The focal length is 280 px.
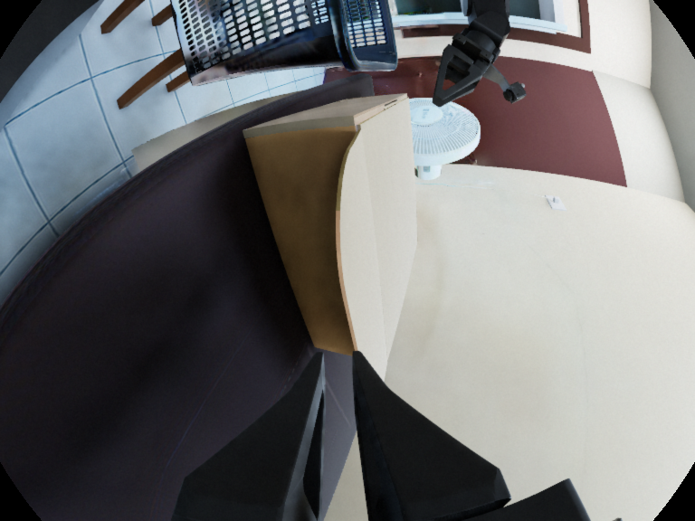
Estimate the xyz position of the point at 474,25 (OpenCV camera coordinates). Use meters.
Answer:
(0.195, -0.360, 0.284)

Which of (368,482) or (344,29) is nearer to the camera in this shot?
(368,482)

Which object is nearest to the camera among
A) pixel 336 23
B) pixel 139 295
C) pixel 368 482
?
pixel 368 482

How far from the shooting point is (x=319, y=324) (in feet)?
0.796

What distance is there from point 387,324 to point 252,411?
0.131 meters

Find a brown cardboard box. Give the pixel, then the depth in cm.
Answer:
(331,189), 15.5 cm

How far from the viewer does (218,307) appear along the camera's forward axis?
0.487ft

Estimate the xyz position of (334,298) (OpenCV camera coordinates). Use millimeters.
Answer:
(-10, 29, 213)

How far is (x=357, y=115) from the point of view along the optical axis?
129mm

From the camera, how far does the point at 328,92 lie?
255 mm

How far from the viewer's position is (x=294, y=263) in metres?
0.205

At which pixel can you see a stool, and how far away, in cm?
(141, 86), 48.8 cm

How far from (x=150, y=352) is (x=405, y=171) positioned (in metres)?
0.259

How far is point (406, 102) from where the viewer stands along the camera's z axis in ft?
0.866

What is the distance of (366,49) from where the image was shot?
57.4 centimetres

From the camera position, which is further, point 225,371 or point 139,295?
point 225,371

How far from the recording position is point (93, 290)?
76 mm

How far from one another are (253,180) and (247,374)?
13.3 centimetres

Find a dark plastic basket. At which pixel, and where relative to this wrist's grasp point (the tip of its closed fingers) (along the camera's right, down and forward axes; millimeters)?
(321,40), offset (-32, -344, 189)

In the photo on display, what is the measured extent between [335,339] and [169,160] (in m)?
0.200
